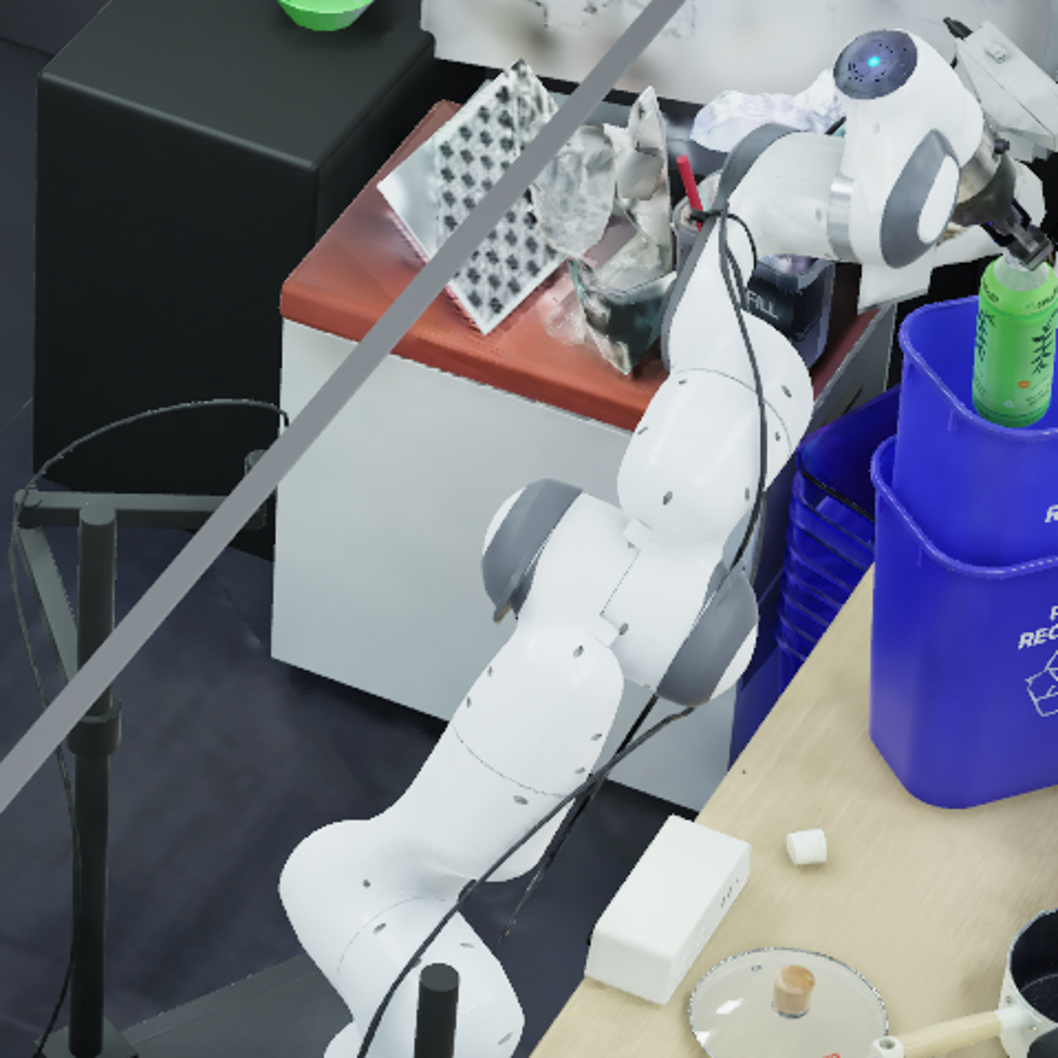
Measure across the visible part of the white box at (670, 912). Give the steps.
Physical size ≈ 9.2 cm
Edge pixels: (624, 881), (709, 938)
Size in pixels = sqrt((709 - 624)^2 + (938 - 881)^2) = 102 px
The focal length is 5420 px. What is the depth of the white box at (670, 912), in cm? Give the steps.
Depth = focal length * physical size / size in pixels = 5420 * 9.2 / 102 = 488.9 cm
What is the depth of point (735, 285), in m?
4.225
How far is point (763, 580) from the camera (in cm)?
569.9
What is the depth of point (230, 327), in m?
6.046
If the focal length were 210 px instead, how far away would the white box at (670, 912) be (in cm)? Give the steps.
Depth = focal length * physical size / size in pixels = 210 * 9.2 / 102 = 18.9 cm
